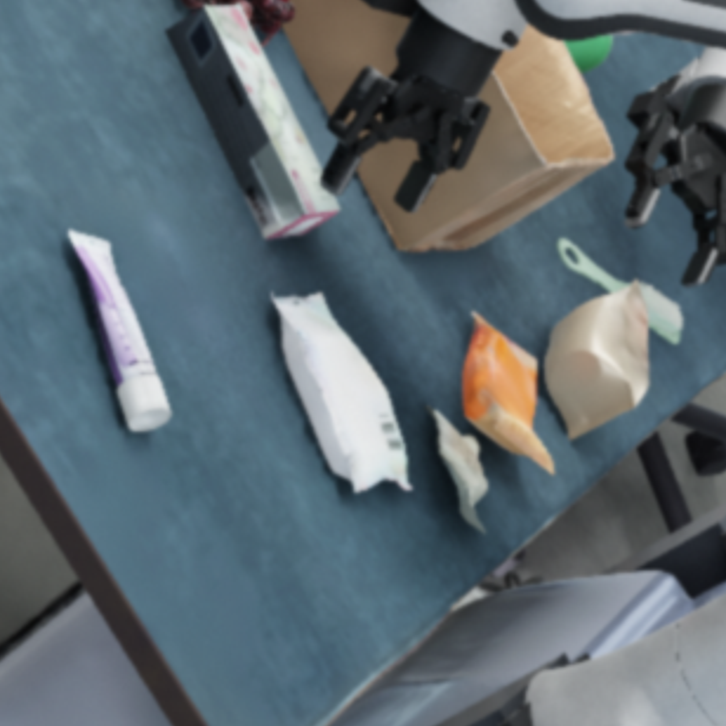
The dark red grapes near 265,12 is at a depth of 4.59 meters.
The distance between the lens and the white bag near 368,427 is 4.42 meters.
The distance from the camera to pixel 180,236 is 4.39 meters.
